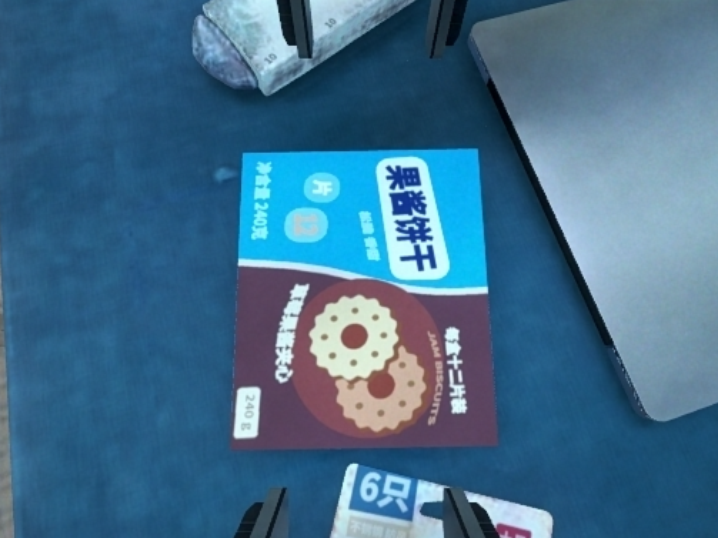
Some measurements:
(1) If you measured straight from the spot at pixel (680,204) to the spot at pixel (351,200) with a ruler, what would you get, in m? No need to be exact.
Solution: around 0.23 m
(2) I want to know how far the spot at pixel (645,371) is from the camera. Answer in m. No need to be exact.
Solution: around 0.22 m
(3) Is the spot at pixel (680,204) less than 0.4 m out from the lens?
Solution: yes
(4) Could you work out the distance between the spot at pixel (269,523) and the spot at pixel (381,383), in m? No need to be exact.
Solution: around 0.08 m
